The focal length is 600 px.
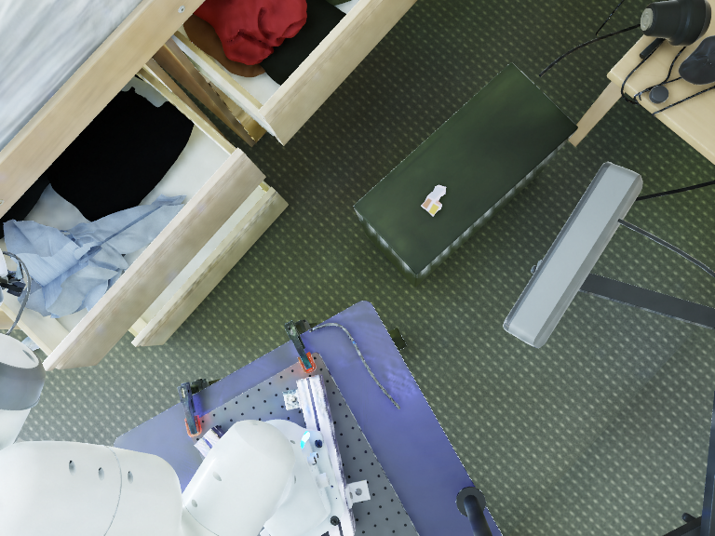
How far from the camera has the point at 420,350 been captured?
1.908 m

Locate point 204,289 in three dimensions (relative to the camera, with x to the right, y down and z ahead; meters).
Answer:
(-0.477, 0.068, 1.878)

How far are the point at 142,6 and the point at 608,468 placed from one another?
5.710ft

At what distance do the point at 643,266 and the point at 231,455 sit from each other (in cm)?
156.4

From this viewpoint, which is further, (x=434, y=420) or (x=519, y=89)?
(x=519, y=89)

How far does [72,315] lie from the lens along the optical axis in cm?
143.1

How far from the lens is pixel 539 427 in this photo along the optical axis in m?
1.854

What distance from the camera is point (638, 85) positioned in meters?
1.166

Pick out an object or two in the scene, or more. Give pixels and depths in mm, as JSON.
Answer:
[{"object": "black cylinder", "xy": [655, 22], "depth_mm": 1088}, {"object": "drawer", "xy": [351, 47], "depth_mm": 1355}]

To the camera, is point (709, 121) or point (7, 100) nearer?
point (7, 100)

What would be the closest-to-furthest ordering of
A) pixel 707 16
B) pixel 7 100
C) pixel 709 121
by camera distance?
pixel 7 100
pixel 707 16
pixel 709 121

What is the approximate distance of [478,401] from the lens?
6.159ft

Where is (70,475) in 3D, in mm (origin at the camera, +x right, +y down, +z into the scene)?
(-274, 198, 574)

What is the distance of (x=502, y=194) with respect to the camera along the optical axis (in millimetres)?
1472

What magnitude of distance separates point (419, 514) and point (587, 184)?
122.9 cm

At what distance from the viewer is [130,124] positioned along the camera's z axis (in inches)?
54.80

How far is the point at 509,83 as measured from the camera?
4.915 feet

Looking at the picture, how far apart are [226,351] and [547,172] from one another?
46.70 inches
